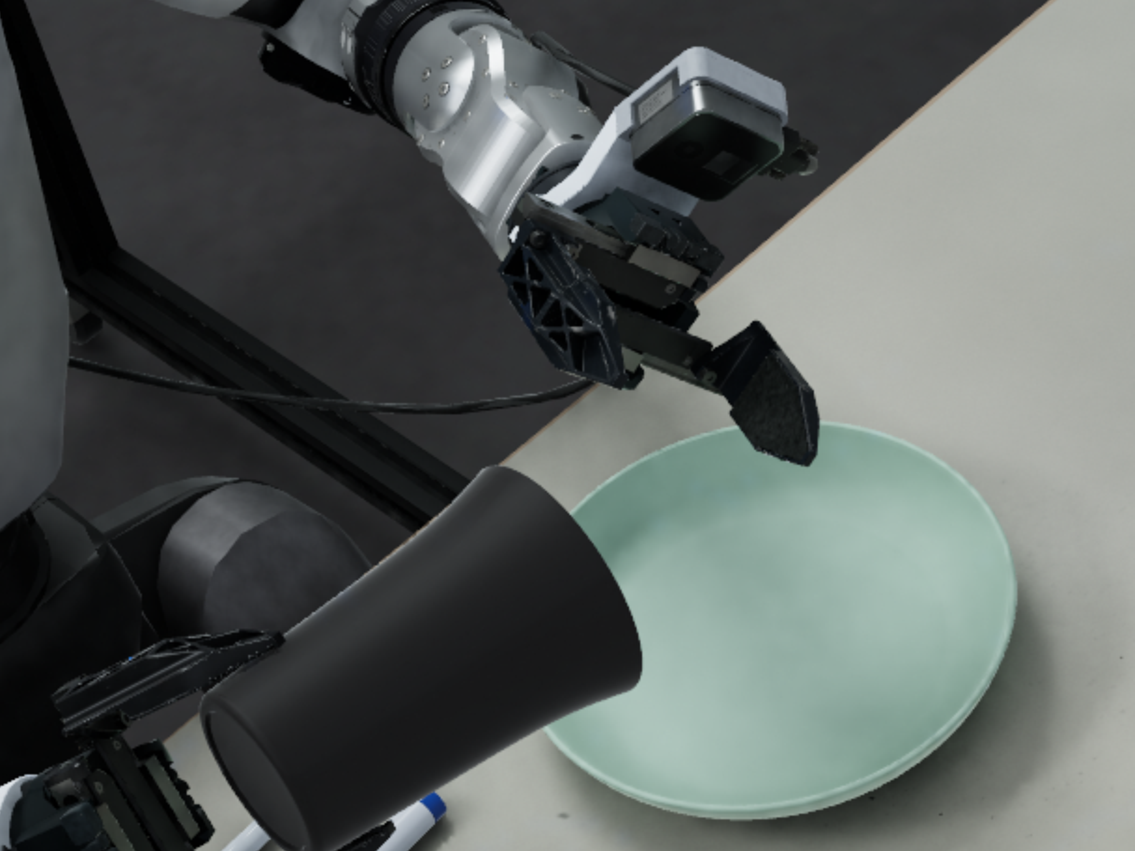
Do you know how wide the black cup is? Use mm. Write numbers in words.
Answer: Sixty-eight millimetres.
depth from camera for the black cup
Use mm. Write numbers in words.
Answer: One thousand seventy-three millimetres.
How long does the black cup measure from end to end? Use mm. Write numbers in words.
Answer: One hundred thirty-six millimetres.
